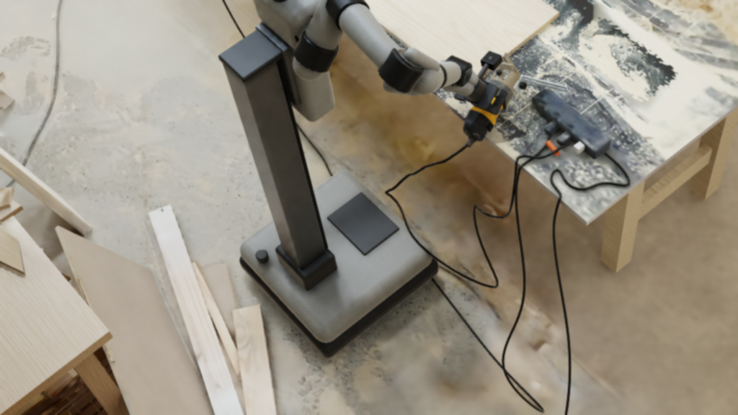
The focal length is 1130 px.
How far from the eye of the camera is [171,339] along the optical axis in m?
3.667

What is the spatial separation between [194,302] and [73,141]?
3.041ft

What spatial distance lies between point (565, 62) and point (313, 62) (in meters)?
0.786

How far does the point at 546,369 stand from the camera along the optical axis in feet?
11.691

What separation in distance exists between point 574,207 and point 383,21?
80.4 centimetres

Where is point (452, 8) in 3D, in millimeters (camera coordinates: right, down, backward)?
(239, -567, -3207)

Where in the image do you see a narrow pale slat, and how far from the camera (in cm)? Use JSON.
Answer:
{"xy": [207, 362], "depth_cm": 364.4}

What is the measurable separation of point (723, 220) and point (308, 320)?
1.441 metres

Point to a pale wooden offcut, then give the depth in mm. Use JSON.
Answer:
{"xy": [254, 338], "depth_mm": 3679}

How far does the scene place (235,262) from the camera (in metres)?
3.898

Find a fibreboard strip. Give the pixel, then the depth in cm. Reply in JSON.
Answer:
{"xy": [212, 275], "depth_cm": 386.6}

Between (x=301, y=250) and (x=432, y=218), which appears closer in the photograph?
(x=301, y=250)

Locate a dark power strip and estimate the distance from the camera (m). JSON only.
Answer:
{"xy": [583, 128], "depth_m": 2.903}

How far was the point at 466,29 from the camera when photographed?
10.363 feet

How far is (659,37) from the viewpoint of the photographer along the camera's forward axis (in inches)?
121.77

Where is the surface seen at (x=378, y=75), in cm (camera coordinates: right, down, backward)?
(3.4, -50.3, -428.8)

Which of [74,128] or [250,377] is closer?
[250,377]

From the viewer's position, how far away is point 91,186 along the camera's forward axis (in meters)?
4.144

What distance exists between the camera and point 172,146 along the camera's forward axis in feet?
13.798

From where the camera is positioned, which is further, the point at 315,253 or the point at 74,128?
the point at 74,128

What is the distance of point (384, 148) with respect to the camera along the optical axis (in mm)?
4096
